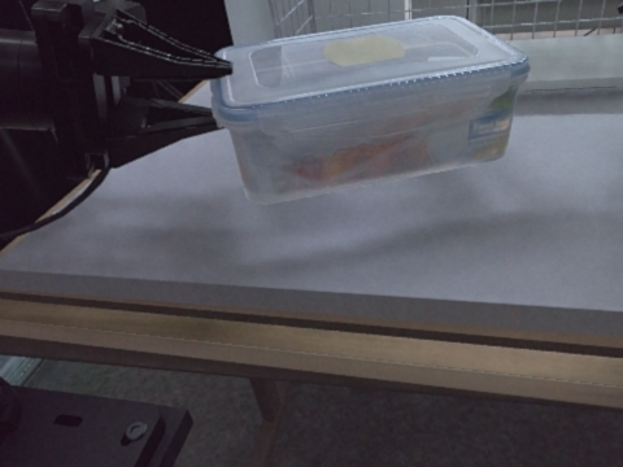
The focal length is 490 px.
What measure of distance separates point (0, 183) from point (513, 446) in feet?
4.300

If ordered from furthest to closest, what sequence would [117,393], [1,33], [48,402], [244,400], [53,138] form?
[53,138], [117,393], [244,400], [1,33], [48,402]

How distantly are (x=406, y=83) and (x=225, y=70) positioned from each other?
4.50 inches

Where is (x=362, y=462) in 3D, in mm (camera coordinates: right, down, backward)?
(87, 385, -815)

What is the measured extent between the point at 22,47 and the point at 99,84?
0.141ft

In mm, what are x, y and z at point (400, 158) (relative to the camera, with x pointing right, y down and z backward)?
(57, -48, -309)

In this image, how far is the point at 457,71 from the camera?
280 mm

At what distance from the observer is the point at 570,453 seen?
2.528 ft

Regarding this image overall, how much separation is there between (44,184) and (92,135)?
1307 mm

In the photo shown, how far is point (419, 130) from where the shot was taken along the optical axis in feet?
0.981

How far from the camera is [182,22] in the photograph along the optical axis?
1.753m

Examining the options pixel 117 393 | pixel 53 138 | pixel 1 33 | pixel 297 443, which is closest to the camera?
pixel 1 33

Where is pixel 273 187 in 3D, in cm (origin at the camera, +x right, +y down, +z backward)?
(-2.3, -2.9, -30.5)

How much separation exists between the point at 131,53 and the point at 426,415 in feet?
2.590

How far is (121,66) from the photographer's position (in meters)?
0.278

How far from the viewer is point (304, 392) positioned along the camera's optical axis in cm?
94.5

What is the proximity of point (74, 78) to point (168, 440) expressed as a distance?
202mm

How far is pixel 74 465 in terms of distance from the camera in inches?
8.60

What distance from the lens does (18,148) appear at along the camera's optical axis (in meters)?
1.361

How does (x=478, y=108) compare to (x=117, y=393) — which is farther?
(x=117, y=393)

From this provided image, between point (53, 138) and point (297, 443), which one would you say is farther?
point (53, 138)

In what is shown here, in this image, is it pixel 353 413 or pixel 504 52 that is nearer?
pixel 504 52

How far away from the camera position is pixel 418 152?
0.309 metres
